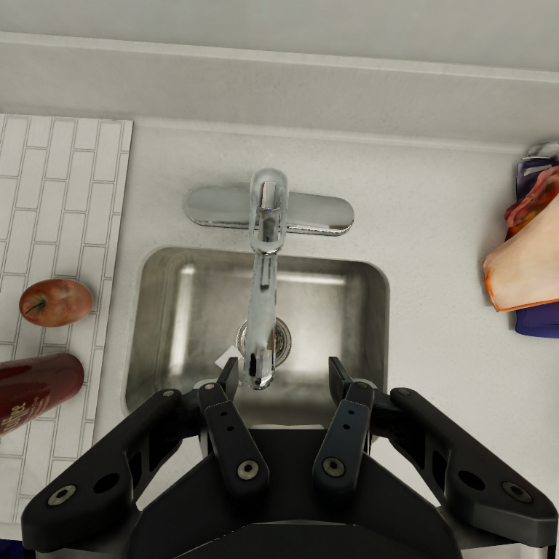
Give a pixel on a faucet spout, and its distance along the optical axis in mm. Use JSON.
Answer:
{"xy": [256, 349], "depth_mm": 174}

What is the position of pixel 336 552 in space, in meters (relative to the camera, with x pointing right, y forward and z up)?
(0.008, 0.030, -0.038)

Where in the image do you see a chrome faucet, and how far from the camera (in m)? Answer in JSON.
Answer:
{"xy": [268, 180], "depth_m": 0.233}

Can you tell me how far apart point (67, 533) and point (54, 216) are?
42.8cm

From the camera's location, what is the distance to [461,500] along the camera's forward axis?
0.199 feet

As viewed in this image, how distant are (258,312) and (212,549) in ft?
0.505

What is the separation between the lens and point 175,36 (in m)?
0.245

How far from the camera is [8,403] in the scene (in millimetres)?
216

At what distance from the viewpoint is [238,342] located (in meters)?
0.470

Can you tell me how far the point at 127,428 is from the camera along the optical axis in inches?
3.32

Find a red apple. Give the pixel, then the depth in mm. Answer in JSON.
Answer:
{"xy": [35, 306], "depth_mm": 262}

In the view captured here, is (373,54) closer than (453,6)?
No

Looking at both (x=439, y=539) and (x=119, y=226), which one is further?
(x=119, y=226)

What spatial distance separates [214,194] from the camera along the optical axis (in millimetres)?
326

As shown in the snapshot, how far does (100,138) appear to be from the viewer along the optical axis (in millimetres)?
343

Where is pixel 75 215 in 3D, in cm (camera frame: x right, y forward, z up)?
(-30.8, 33.1, 9.7)

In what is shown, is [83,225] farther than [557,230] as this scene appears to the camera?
Yes

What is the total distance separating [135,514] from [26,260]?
17.05 inches

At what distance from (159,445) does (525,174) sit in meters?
0.539

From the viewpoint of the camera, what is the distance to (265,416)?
37.9 centimetres
